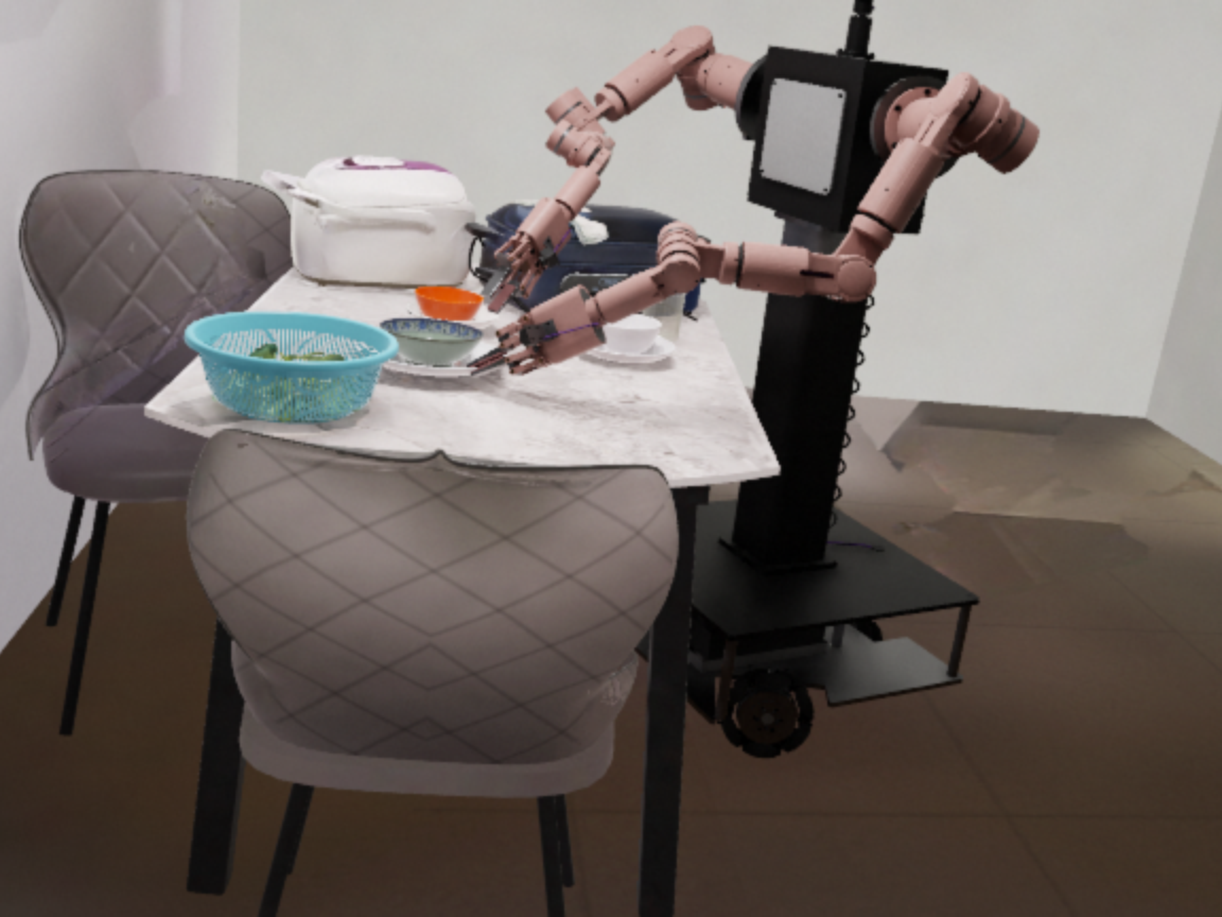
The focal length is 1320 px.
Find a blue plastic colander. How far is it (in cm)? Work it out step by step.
Location: (327, 370)
Edge pixels: (204, 368), (381, 368)
Apparent span = 381 - 204 = 177 px
True span ~ 21.7 cm
Distance = focal length * true span / apparent span = 1320 * 21.7 / 177 = 161.8 cm
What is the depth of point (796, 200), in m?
2.309
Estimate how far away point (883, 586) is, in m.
2.491
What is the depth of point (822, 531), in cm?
252.4
